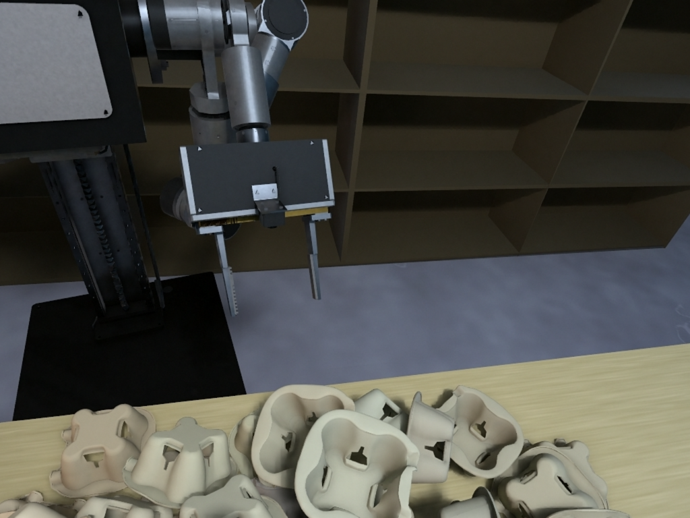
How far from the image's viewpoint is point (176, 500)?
1.424ft

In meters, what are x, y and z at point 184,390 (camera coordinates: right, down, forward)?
(-0.394, 0.323, 1.057)

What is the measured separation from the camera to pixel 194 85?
520mm

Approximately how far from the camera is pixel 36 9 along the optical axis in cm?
51.6

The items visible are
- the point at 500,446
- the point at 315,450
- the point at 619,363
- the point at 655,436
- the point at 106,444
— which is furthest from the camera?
the point at 619,363

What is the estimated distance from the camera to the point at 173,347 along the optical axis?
1.16 m

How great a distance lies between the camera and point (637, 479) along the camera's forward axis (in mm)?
560

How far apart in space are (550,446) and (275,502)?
0.34m

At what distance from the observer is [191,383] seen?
3.527 ft

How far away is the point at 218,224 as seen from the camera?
1.545ft

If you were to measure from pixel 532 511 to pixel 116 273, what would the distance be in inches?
40.19

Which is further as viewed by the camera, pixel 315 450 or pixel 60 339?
pixel 60 339

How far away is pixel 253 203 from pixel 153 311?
86.1cm

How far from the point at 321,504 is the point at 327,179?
333mm

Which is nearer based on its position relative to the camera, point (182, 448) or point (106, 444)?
point (182, 448)

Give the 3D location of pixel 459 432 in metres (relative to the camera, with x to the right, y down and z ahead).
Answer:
(0.156, 0.235, 0.586)

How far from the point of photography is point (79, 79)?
57.7 centimetres
